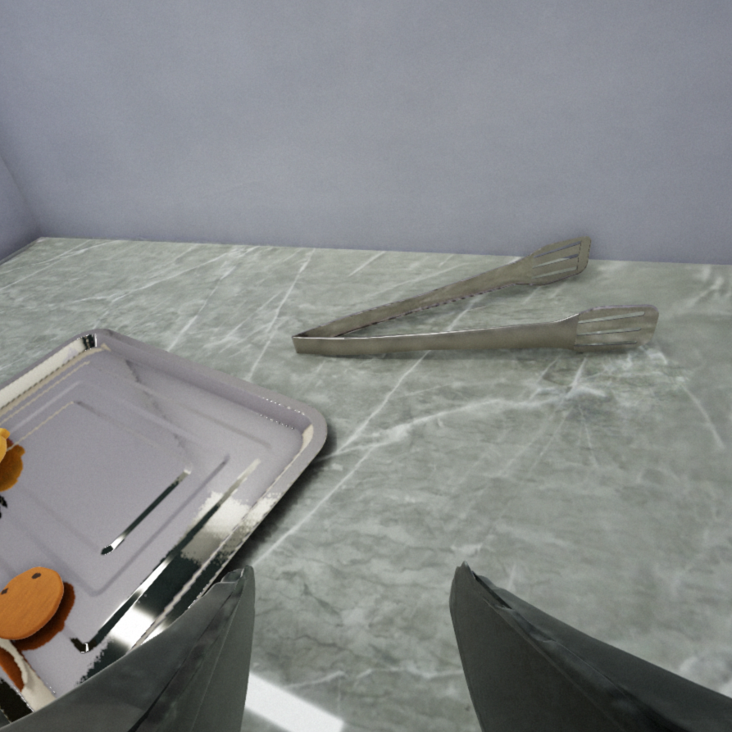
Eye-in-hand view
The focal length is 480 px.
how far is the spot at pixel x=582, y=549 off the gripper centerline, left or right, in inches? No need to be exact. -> right: 6 inches
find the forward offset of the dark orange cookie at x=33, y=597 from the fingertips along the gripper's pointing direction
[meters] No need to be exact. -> 0.11 meters
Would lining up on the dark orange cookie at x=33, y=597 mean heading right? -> no
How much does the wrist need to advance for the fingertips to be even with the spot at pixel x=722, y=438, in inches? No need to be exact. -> 7 inches
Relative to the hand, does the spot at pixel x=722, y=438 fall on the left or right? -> right
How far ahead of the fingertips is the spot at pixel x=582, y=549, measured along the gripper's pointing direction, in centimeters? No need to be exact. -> 11 centimeters
